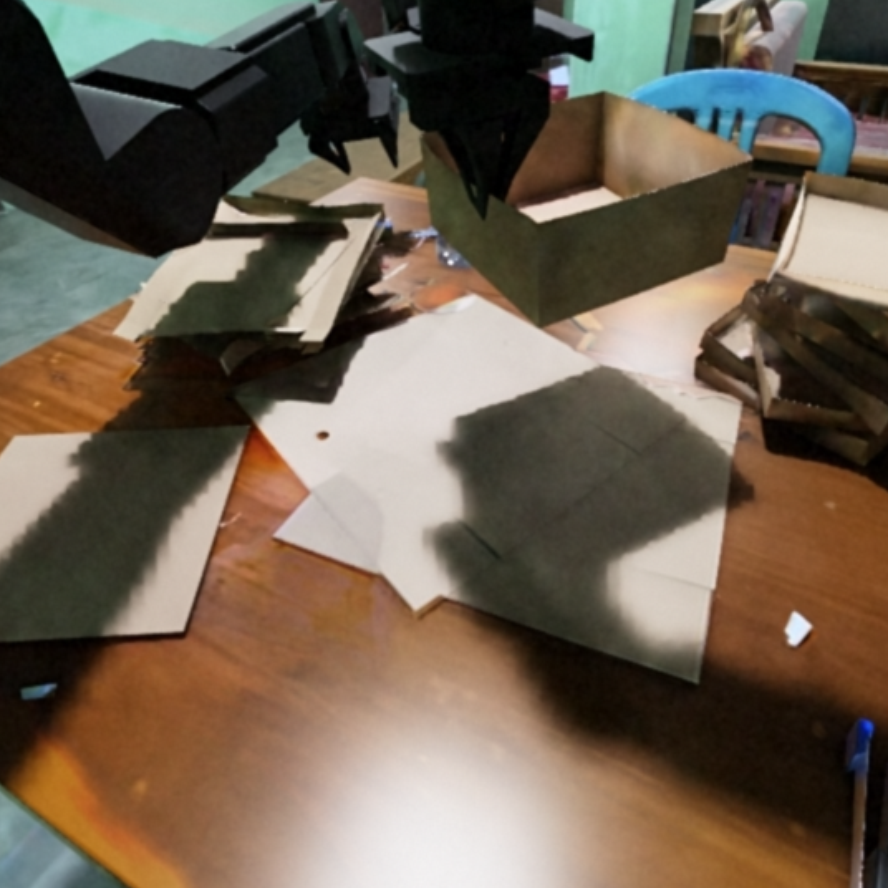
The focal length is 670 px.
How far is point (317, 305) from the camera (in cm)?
59.8
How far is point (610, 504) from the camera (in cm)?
48.5
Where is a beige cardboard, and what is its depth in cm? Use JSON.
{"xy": [371, 211], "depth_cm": 69.3}
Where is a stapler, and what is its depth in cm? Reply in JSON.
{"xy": [882, 878], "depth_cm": 28.6}
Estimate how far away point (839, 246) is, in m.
0.510
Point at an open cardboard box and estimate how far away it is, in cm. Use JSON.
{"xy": [593, 174], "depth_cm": 54.0}
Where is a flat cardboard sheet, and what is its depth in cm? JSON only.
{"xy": [446, 400], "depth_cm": 58.9}
